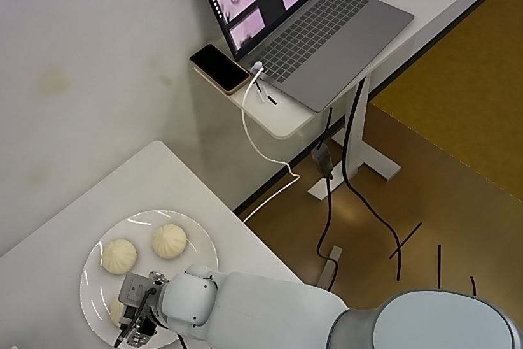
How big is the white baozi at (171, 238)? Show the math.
True size: about 7.6 cm
Edges: (157, 253), (181, 229)
Apparent size = sqrt((181 - 157)^2 + (253 - 229)^2) = 34 px
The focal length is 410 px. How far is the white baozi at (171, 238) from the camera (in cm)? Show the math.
Distance from the camera = focal length * true size / apparent size = 410 * 7.6 / 34 = 91.6 cm
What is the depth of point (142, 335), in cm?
73.4
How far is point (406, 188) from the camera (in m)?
1.738
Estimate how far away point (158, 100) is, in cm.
104.1
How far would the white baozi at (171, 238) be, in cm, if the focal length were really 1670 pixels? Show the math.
Distance from the camera = focal length * true size / apparent size = 1670 * 7.6 / 34 = 373.3 cm
